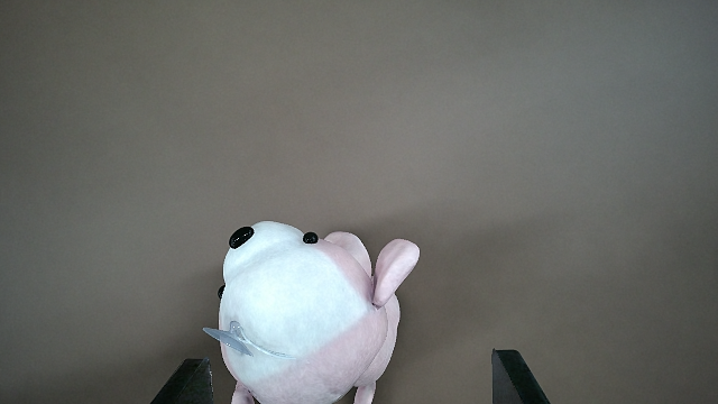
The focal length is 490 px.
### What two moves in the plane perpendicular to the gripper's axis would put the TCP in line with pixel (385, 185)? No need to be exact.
The gripper should go 2 centimetres right and 3 centimetres up.

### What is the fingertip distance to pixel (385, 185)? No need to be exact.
Roughly 28 centimetres.

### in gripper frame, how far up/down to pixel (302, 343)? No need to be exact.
The gripper's vertical error to pixel (302, 343), expressed in its own frame, is 4 centimetres down.

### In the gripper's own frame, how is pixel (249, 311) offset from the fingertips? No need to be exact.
The TCP reaches pixel (249, 311) after a tool-frame translation of 6 centimetres left, 2 centimetres down and 10 centimetres forward.

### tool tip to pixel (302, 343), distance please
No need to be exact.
11 centimetres in a straight line.

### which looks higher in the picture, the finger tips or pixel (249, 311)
Pixel (249, 311) is higher in the picture.

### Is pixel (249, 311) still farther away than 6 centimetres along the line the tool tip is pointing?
Yes.

